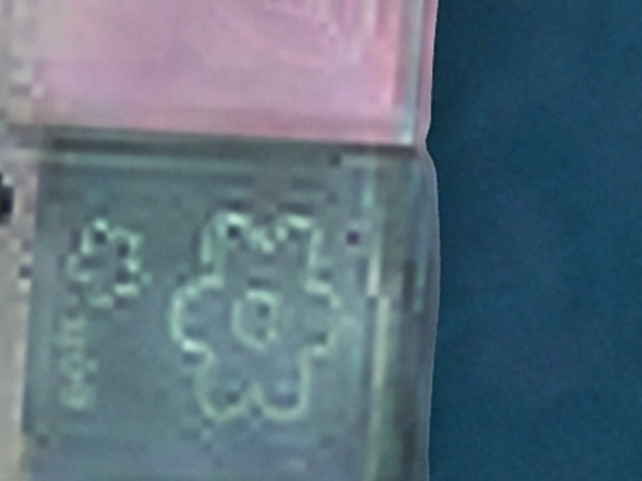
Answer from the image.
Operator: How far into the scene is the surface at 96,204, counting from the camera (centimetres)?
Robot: roughly 12.0 cm
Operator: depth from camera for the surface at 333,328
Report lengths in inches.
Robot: roughly 5.0 in
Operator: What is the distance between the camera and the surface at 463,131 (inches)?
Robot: roughly 6.9 in
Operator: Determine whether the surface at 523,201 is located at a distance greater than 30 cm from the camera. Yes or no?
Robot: no
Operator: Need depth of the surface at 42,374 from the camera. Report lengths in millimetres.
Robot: roughly 120 mm
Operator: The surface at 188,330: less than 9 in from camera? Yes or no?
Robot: yes
